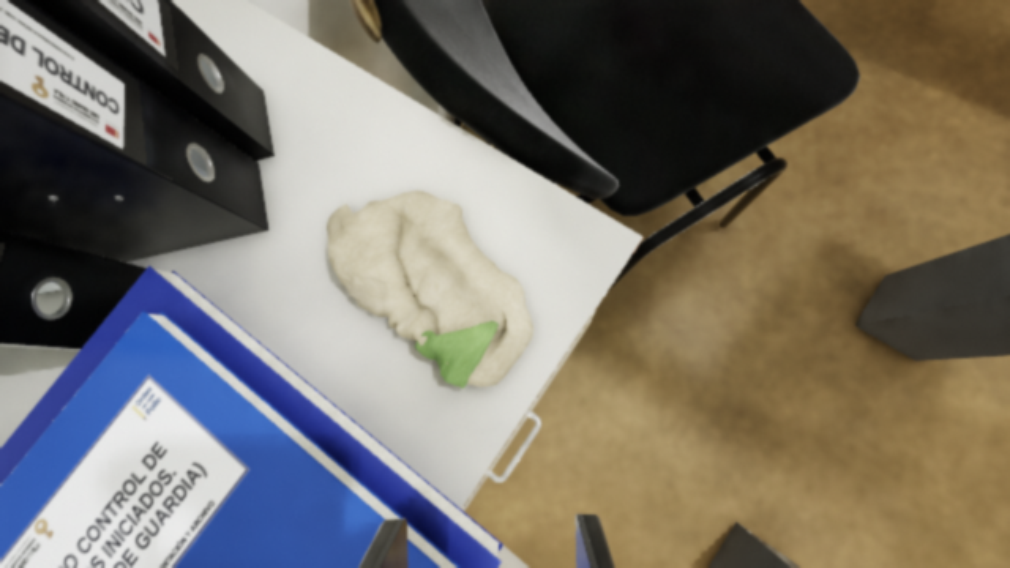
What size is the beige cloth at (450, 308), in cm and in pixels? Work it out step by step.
Physical size ≈ 19.1 cm
Edge pixels: (367, 203), (504, 376)
Apparent size = √((504 - 367)² + (376 - 203)²) = 221 px
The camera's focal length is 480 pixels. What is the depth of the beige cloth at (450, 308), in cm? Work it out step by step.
Depth = focal length · physical size / apparent size = 480 · 19.1 / 221 = 41.5 cm
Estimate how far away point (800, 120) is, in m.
0.68
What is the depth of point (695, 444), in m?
1.01
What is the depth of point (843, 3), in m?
1.16
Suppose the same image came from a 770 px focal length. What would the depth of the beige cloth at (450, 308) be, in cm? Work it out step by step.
Depth = focal length · physical size / apparent size = 770 · 19.1 / 221 = 66.5 cm
